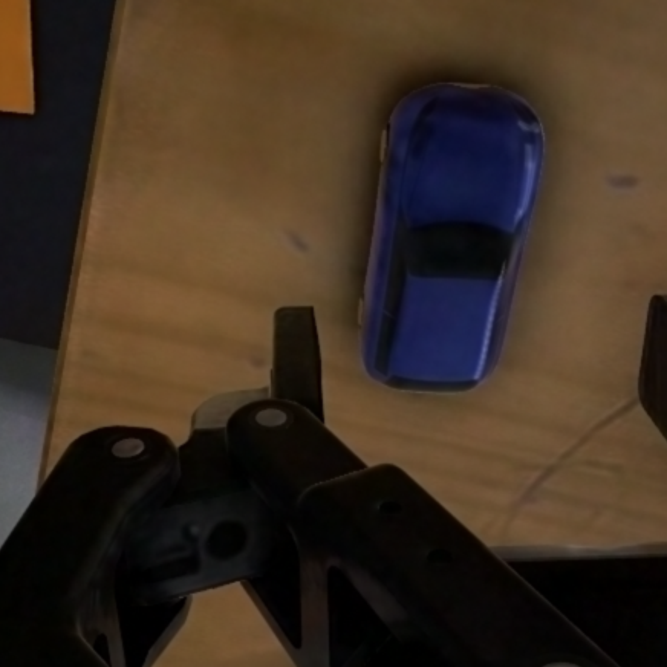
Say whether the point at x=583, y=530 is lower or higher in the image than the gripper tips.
In the image, the point at x=583, y=530 appears lower than the gripper tips.

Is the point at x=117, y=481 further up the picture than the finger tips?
No.

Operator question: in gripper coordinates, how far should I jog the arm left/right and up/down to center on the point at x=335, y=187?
Aligning the claw with the point at x=335, y=187 in gripper coordinates takes 0.9 inches left and 0.6 inches up.

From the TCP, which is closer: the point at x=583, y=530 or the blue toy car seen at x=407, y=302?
In the comparison of the point at x=583, y=530 and the blue toy car seen at x=407, y=302, the gripper's nearest is the blue toy car seen at x=407, y=302.

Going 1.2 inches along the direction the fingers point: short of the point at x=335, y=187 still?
Yes

